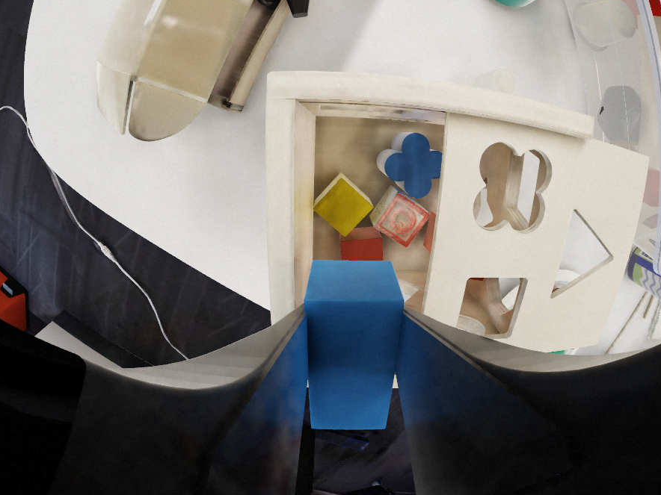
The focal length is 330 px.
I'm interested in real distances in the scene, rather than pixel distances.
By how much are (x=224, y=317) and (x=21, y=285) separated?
1206 millimetres

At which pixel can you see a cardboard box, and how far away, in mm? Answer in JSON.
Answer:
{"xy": [208, 5], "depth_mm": 117}

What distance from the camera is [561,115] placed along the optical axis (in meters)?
0.104

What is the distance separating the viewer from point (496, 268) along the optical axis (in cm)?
13.9

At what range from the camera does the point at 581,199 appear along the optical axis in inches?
4.99

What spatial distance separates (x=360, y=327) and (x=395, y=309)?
0.039 ft

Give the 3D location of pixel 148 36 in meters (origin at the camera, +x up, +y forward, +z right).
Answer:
(0.098, 0.114, -0.085)

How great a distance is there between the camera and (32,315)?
4.026 feet

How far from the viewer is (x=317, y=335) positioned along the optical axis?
0.097m

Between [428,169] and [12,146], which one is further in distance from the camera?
[12,146]

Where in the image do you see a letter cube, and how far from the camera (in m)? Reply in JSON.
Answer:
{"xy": [392, 211], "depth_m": 0.220}

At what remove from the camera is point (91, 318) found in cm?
120.5

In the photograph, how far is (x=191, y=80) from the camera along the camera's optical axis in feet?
0.440

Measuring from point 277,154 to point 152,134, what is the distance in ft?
0.298

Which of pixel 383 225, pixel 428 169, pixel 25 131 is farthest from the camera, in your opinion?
pixel 25 131

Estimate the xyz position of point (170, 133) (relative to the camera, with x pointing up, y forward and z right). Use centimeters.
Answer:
(6.1, 15.4, -8.6)

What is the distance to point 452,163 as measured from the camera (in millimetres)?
123

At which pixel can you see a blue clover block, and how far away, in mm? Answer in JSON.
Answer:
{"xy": [407, 156], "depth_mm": 197}

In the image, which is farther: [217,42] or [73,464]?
[217,42]

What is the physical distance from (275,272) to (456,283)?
81 mm
